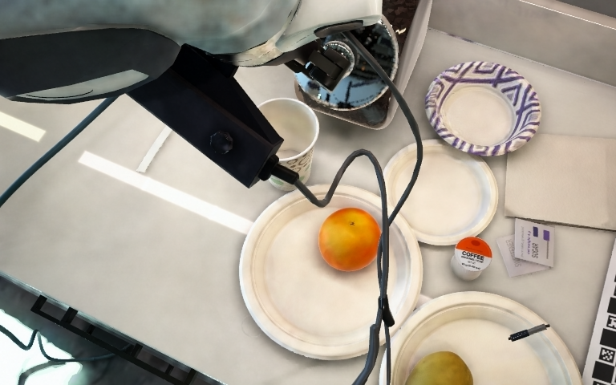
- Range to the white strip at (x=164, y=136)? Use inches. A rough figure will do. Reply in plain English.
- Around 33 in.
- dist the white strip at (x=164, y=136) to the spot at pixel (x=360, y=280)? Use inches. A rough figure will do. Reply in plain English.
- My estimate is 13 in.
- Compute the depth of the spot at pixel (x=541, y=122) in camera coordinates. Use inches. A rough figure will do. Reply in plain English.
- Roughly 32 in from the viewpoint.
